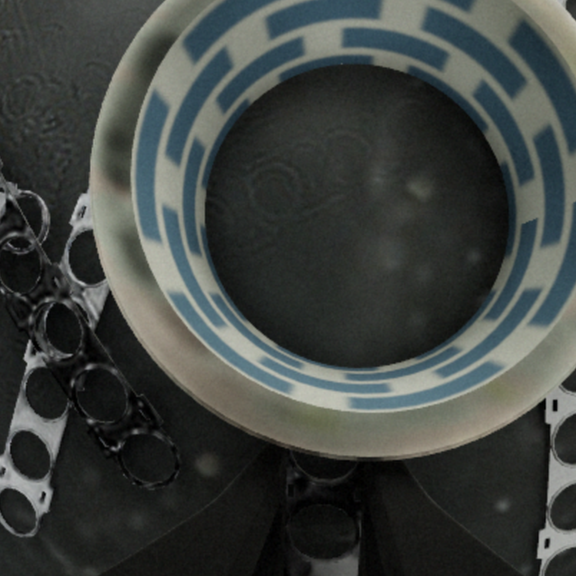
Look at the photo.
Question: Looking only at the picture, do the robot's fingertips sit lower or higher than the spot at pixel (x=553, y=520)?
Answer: In the picture, the robot's fingertips appear higher than the spot at pixel (x=553, y=520).

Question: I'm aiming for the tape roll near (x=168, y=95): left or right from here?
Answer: Hmm, left.

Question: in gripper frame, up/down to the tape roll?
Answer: Should be 7.4 cm up.

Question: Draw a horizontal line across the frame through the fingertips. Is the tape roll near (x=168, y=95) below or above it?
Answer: The tape roll near (x=168, y=95) appears above the fingertips in the frame.

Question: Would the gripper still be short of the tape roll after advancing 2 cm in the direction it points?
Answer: No.

